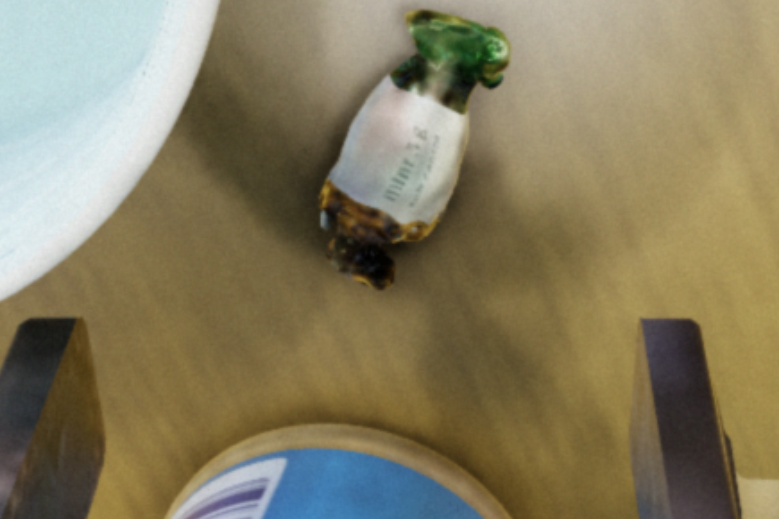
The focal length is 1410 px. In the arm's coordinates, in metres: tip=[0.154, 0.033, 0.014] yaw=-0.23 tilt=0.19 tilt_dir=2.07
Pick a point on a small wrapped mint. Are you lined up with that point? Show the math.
Small wrapped mint: pixel (385, 151)
Spot straight below the gripper: (441, 182)
Offset right in the picture ≈ -0.008 m
Offset up in the picture ≈ 0.007 m
Picture right, in the arm's axes = (cos(yaw), sin(yaw)) = (cos(-0.23), sin(-0.23)) = (0.974, -0.228)
Picture up, in the arm's axes = (-sin(yaw), cos(yaw)) = (0.228, 0.974)
Move = offset right × picture right + offset up × picture up = -0.008 × (0.974, -0.228) + 0.007 × (0.228, 0.974) = (-0.006, 0.009) m
New position = tip + move = (0.154, 0.033) + (-0.006, 0.009) = (0.148, 0.042) m
Distance to move = √((-0.006)² + 0.009²) = 0.011 m
Lined up (within 0.02 m)? 0.011 < 0.02, so yes
